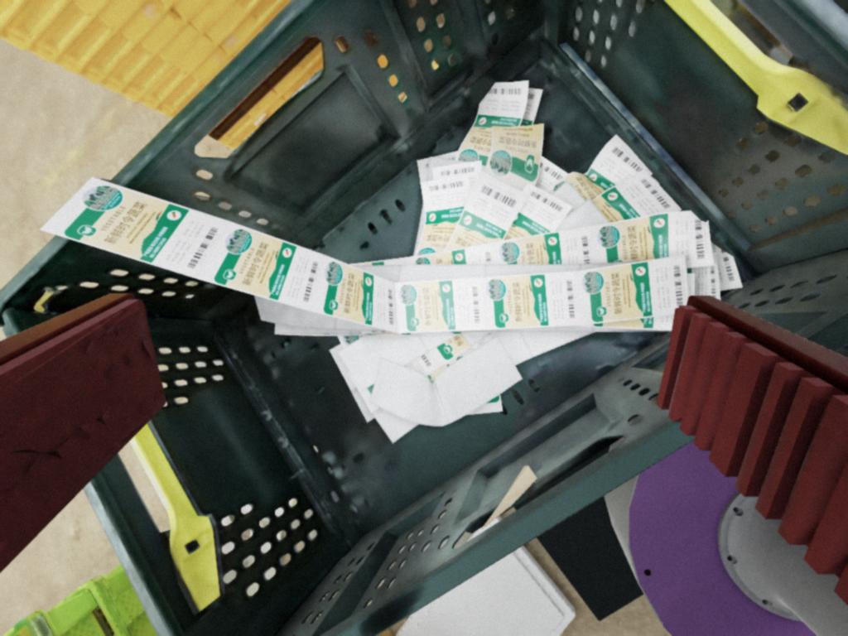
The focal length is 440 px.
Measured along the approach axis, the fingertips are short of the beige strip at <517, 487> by 17.4 cm.
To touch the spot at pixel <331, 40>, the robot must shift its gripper 6.6 cm left, 11.6 cm up and 33.5 cm forward.
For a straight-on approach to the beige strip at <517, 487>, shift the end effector 7.2 cm right and 19.1 cm down.
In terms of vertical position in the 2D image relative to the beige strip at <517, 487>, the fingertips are further up.
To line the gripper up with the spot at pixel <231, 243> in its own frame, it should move 17.4 cm left and 4.8 cm down.
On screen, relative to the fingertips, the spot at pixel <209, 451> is lower.
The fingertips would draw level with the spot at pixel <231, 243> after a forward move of 34.3 cm.
